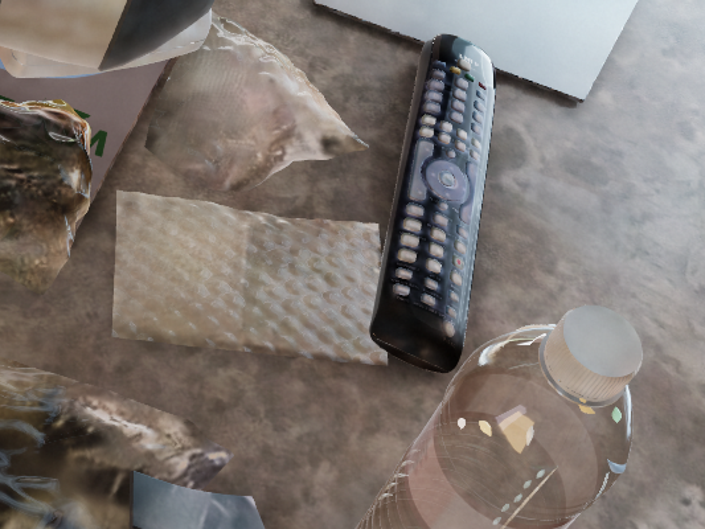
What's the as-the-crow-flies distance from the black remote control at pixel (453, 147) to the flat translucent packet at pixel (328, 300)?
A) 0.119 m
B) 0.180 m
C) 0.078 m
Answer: A
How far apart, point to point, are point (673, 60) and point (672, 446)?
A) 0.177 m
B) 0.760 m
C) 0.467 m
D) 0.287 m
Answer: D
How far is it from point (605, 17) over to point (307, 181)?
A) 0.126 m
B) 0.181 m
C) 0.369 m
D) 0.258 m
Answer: D
